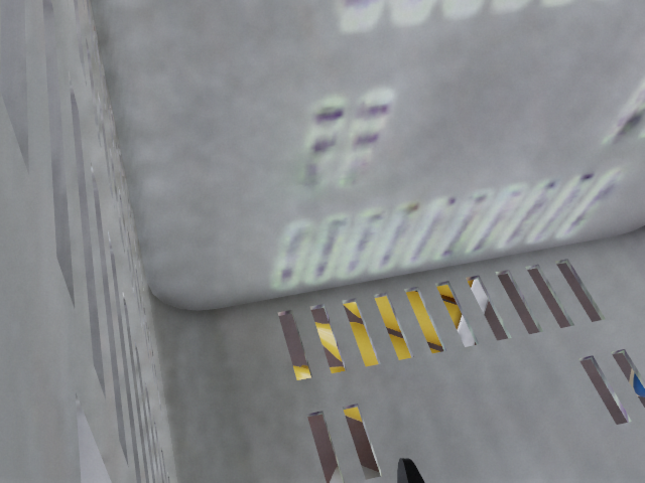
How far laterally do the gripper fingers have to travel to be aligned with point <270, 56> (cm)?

Estimate: 1.6 centimeters to the right.

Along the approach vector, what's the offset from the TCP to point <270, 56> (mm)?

Around 231 millimeters to go.

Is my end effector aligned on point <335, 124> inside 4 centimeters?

No.

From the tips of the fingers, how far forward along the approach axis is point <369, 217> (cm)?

26.7 centimeters along the approach axis.

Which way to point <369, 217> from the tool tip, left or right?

I'm going with right.

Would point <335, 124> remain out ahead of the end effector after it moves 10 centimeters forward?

Yes.

